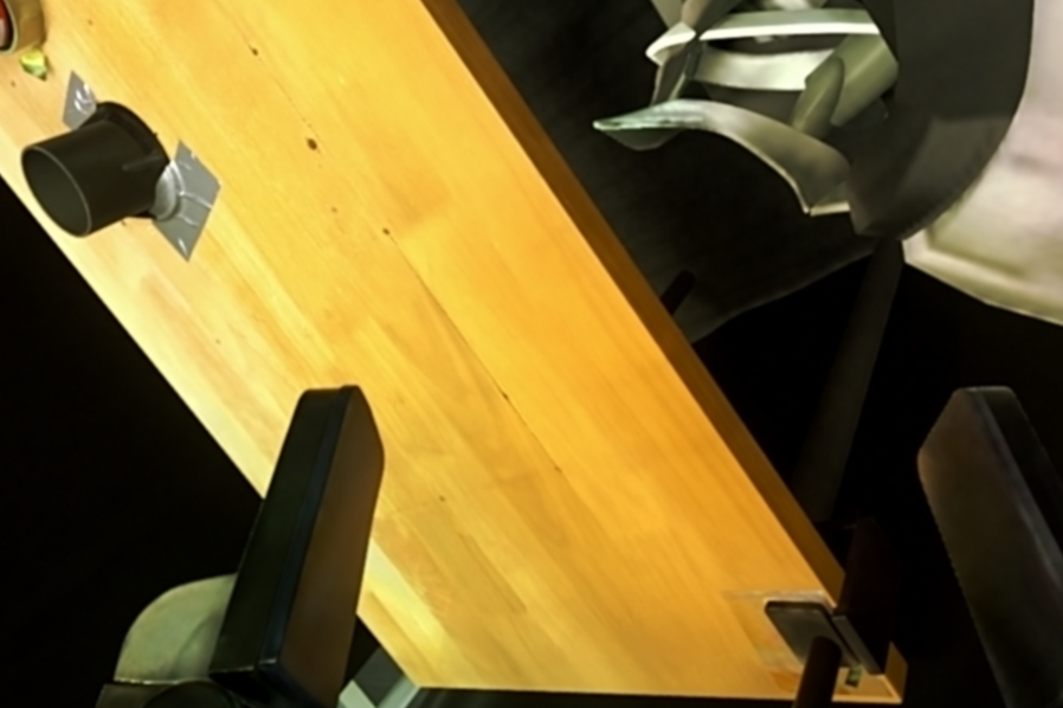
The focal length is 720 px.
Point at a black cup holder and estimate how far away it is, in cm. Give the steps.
Pixel: (111, 160)
Opposite edges: (43, 211), (159, 142)
Span in the image = sqrt((159 - 43)^2 + (211 - 142)^2) = 135 px
Real span: about 11.5 cm
Depth = focal length * real span / span in the image = 720 * 11.5 / 135 = 61.3 cm
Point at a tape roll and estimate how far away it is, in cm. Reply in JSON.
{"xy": [21, 10], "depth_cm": 56.4}
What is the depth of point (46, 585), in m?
0.841
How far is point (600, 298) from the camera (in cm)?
44.0
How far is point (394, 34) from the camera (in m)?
0.423
